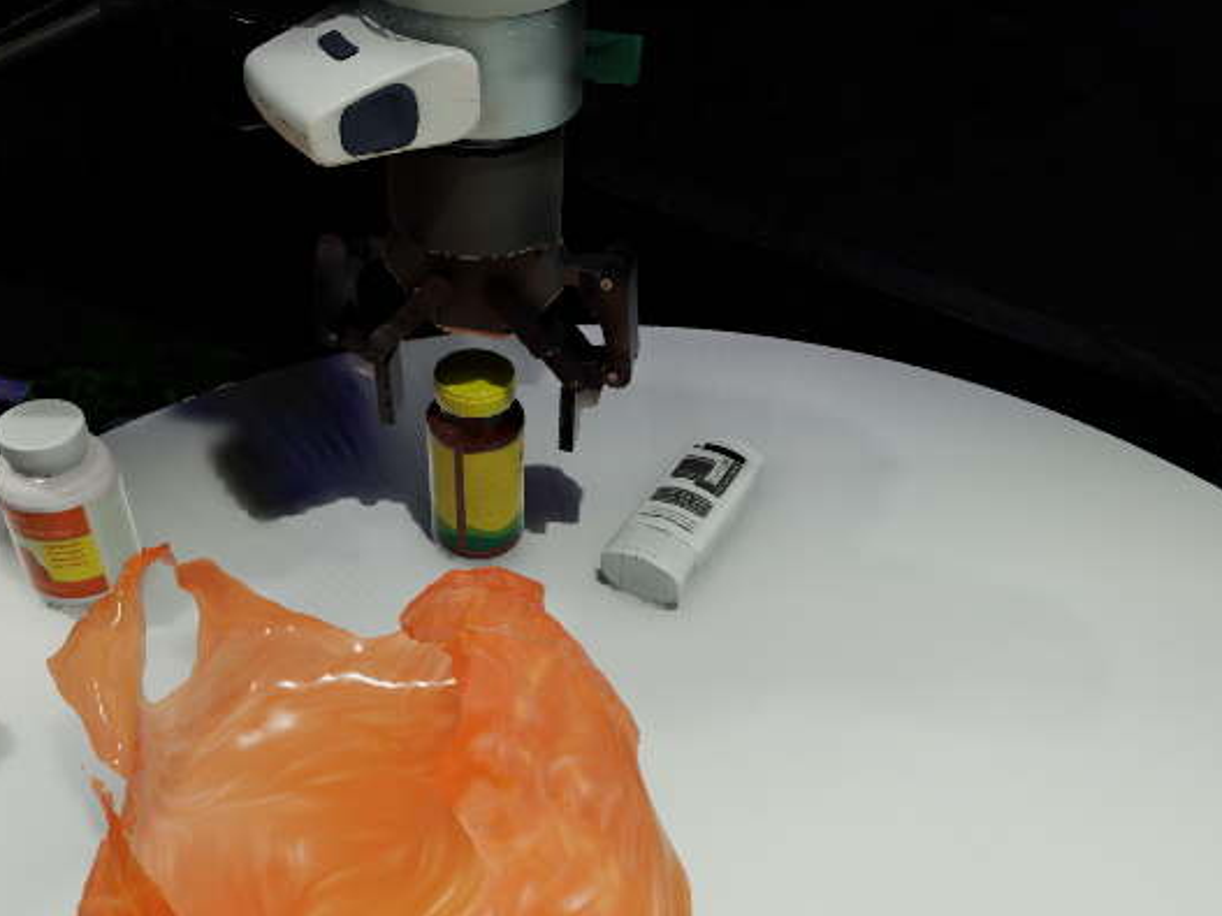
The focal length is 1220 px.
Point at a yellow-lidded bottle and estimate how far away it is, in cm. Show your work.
Location: (464, 451)
Opposite edges: (428, 480), (524, 480)
Span in the image = 524 − 428 = 96 px
Actual span ≈ 4.9 cm
Depth = focal length × actual span / span in the image = 1220 × 4.9 / 96 = 62.3 cm
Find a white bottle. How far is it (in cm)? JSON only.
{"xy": [70, 566], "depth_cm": 59.4}
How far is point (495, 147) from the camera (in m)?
0.48
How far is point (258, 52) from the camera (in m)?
0.46
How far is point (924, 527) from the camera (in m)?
0.70
